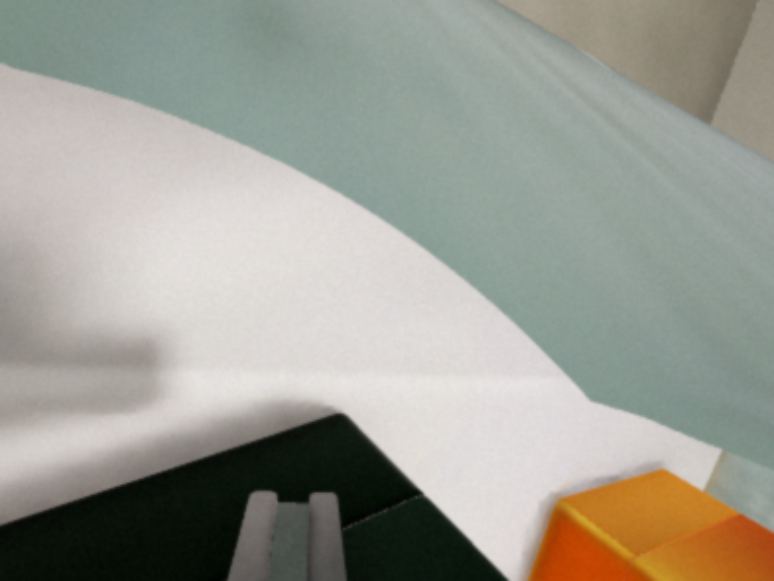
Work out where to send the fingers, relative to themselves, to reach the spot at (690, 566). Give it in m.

Right 0.156 meters; down 0.112 meters; forward 0.088 meters

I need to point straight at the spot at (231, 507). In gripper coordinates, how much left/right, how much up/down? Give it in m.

Left 0.016 meters; down 0.019 meters

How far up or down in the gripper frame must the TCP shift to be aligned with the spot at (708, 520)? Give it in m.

Down 0.123 meters

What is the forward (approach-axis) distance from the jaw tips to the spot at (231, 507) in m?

0.026 meters

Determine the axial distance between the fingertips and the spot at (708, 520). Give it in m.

0.122 meters

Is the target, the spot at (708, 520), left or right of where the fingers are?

Right

